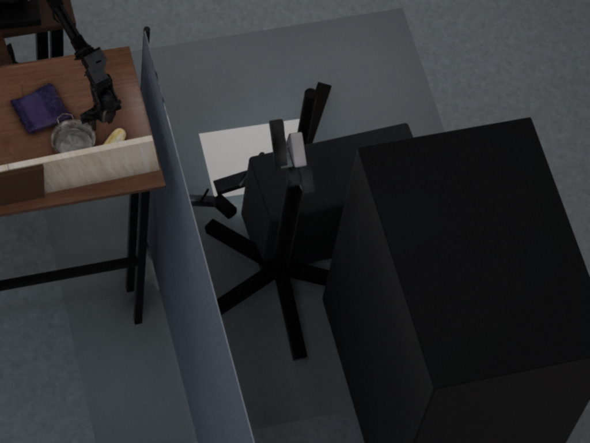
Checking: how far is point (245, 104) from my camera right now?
5.46 m.
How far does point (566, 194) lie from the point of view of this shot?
5.42 m.
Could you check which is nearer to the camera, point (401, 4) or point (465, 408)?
Point (465, 408).
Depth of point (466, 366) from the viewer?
4.26 m.
